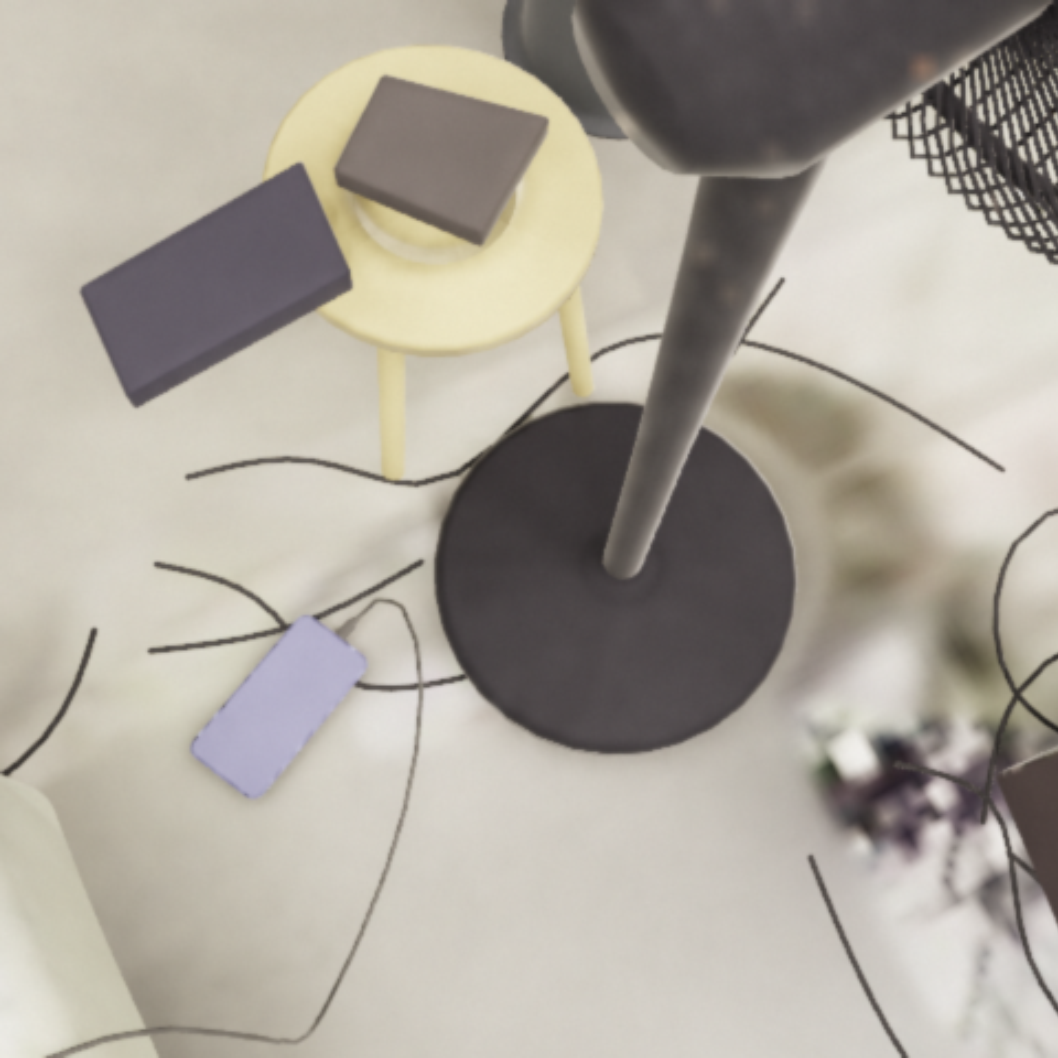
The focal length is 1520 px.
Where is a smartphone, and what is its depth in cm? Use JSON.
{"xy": [228, 741], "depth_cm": 141.8}
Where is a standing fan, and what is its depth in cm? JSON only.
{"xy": [677, 613], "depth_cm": 145.9}
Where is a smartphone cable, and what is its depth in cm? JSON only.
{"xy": [221, 1032], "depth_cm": 101.4}
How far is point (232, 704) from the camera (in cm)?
142.8
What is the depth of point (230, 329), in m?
1.17
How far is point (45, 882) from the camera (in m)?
1.03
